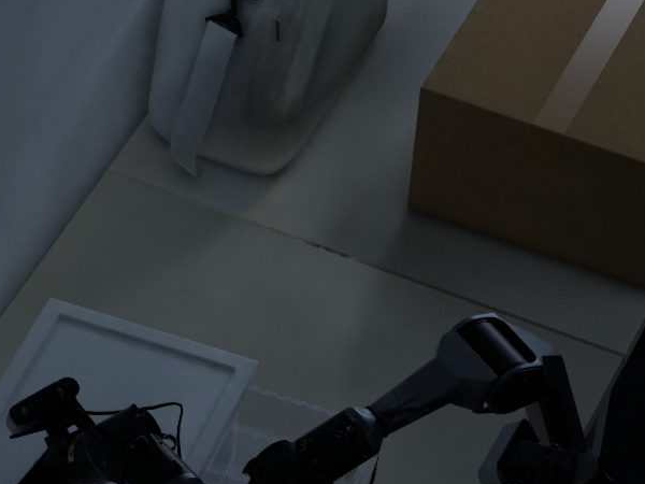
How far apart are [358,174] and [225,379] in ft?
2.15

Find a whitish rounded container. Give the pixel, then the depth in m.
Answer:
[253,74], 4.468 m

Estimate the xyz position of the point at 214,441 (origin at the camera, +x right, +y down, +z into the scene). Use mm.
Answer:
(-116, 214, 3903)

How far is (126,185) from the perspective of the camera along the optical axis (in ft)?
14.85

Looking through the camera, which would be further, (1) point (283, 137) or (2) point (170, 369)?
(1) point (283, 137)

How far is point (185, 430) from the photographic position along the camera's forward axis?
12.845 feet

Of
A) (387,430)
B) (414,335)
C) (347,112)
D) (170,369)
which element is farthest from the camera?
(347,112)

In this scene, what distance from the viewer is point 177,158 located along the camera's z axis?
451.2 cm

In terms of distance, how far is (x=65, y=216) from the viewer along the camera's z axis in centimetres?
445.5

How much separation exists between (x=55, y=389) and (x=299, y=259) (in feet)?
2.51

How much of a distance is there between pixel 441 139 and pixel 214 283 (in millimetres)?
326

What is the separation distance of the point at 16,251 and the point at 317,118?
1.560 feet

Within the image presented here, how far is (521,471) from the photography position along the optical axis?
141.17 inches

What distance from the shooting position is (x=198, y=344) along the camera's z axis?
4005 millimetres

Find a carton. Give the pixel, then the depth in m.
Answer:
(540, 126), 4.353 m

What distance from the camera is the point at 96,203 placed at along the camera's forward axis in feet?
14.76

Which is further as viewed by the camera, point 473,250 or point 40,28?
point 473,250

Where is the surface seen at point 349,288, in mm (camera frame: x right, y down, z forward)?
(33, 57, 4420)

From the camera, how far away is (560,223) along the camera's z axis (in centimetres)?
443.6
